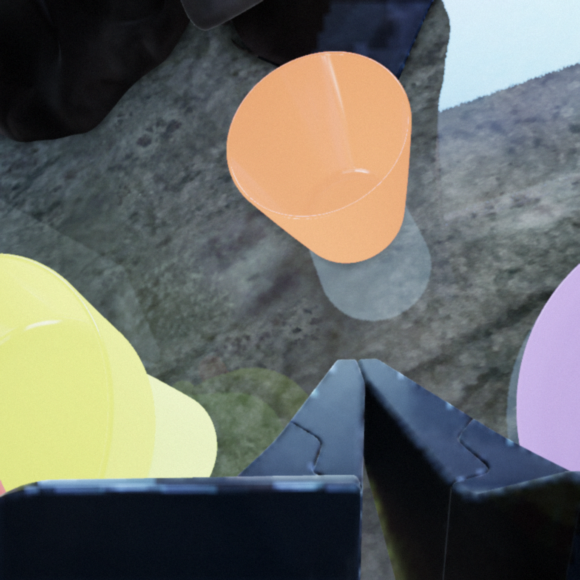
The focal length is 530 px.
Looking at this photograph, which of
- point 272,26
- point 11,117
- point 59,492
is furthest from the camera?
point 11,117

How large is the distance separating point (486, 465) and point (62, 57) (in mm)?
392

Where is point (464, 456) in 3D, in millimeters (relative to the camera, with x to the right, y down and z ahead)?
(21, 20, 65)

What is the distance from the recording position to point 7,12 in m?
0.373

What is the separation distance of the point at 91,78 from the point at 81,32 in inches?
1.65

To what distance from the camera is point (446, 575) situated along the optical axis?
62 mm

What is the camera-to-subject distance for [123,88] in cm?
36.9

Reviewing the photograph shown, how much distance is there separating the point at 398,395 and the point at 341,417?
0.013 metres

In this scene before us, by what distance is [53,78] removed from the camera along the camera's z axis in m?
0.366

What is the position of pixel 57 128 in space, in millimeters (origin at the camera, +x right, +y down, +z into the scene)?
(-163, -113, 373)

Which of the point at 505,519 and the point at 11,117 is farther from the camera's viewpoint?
the point at 11,117

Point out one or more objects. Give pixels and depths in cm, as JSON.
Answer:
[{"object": "orange cup", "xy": [353, 118], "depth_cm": 25.7}]

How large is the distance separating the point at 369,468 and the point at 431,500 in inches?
1.25

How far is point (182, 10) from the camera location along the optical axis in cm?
36.4

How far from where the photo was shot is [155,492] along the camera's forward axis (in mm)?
37

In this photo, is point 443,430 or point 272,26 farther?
point 272,26

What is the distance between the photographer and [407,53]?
0.310 m

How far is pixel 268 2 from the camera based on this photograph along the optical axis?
1.133 feet
